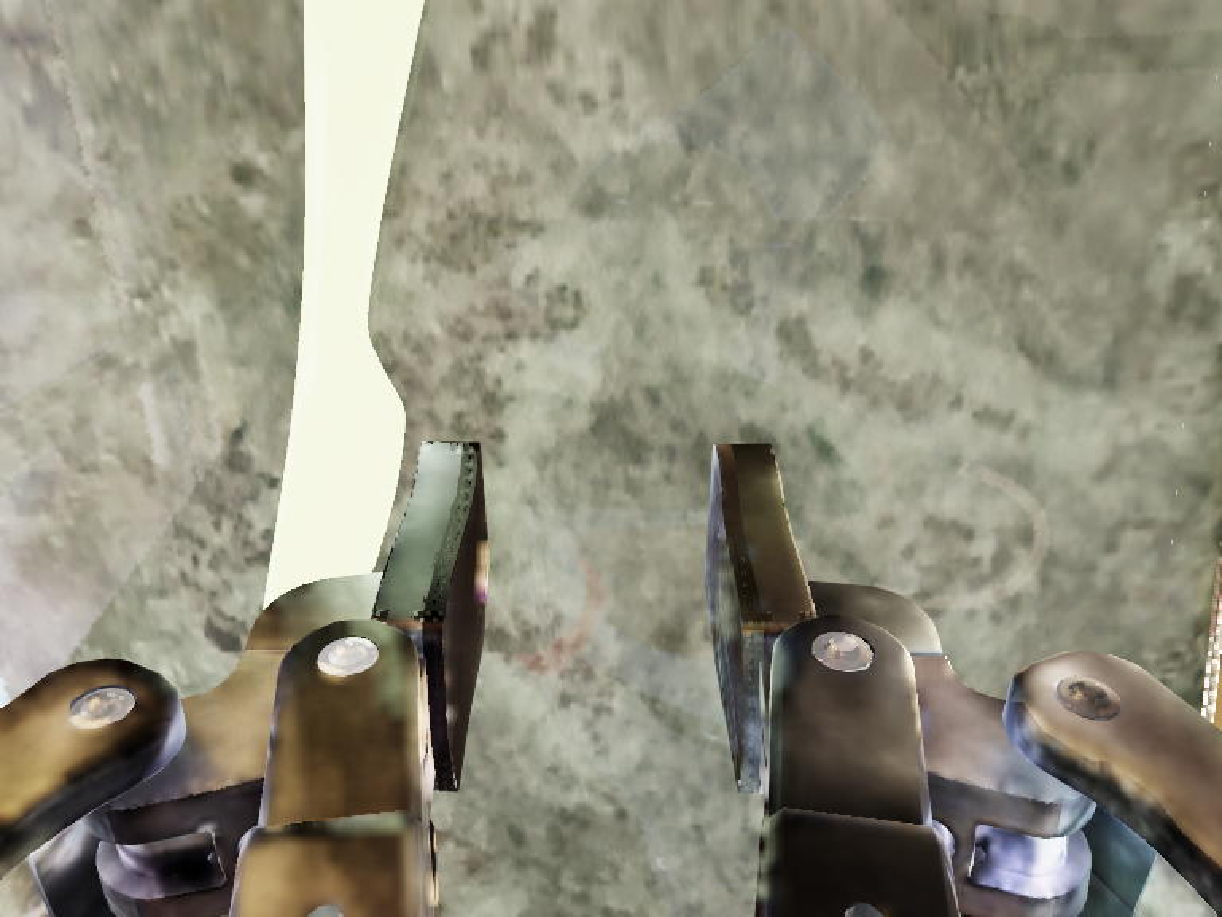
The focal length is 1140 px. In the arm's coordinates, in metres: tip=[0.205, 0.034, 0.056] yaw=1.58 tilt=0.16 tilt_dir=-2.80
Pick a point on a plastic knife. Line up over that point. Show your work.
Plastic knife: at (338, 37)
Where the gripper would land: (621, 363)
Offset right in the image ≈ -0.044 m
Offset up in the image ≈ 0.053 m
Image right, in the arm's axes = (cos(yaw), sin(yaw)) = (cos(1.58), sin(1.58)) = (-0.009, 1.000)
Image up, in the arm's axes = (-sin(yaw), cos(yaw)) = (-1.000, -0.009)
Move = offset right × image right + offset up × image up = -0.044 × (-0.009, 1.000) + 0.053 × (-1.000, -0.009) = (-0.053, -0.044) m
New position = tip + move = (0.205, 0.034) + (-0.053, -0.044) = (0.152, -0.010) m
Distance to move = √((-0.053)² + (-0.044)²) = 0.069 m
Already lined up (within 0.02 m)? 0.069 ≥ 0.02, so no
